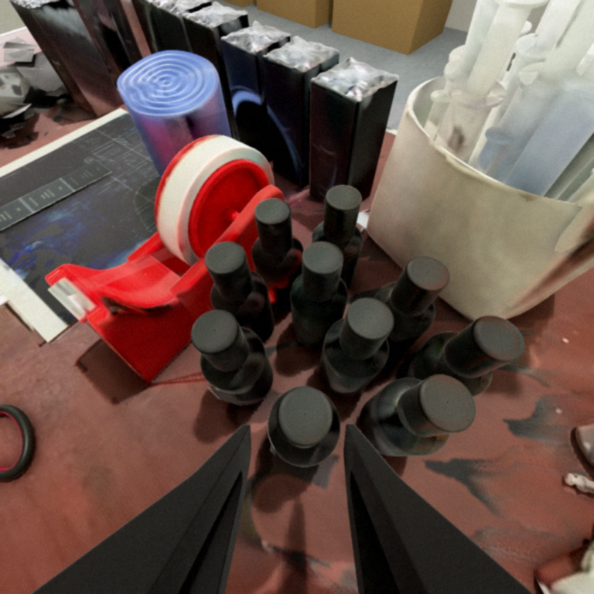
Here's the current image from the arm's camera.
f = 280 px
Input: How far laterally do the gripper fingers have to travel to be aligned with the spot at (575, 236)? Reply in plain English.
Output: 0.126 m right or so.
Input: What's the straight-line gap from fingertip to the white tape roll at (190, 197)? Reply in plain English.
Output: My estimate: 0.136 m.
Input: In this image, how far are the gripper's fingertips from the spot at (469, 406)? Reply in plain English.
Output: Around 0.065 m, I'd say.
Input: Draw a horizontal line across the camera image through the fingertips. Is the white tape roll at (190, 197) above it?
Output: Yes.
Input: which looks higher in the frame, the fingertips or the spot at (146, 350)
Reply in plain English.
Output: In the frame, the spot at (146, 350) appears higher than the fingertips.
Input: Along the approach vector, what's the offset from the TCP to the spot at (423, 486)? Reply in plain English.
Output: 0.041 m or so.
